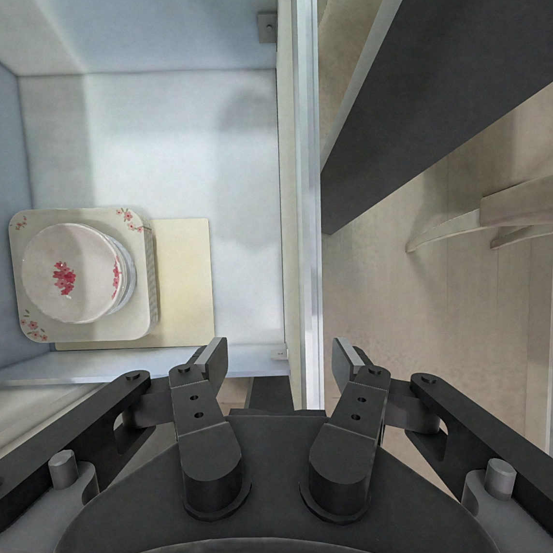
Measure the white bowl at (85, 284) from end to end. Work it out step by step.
Actual size: about 16.0 cm
Endpoints: (35, 305), (107, 241)
Size in the image = sqrt((107 - 35)^2 + (305 - 241)^2) = 96 px
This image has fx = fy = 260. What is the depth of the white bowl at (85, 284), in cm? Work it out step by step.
Depth = focal length * actual size / size in the image = 260 * 16.0 / 96 = 43.3 cm
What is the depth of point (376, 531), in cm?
4.7
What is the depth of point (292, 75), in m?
0.212
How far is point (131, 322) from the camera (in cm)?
47.8
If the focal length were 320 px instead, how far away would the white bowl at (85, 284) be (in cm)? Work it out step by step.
Depth = focal length * actual size / size in the image = 320 * 16.0 / 96 = 53.3 cm
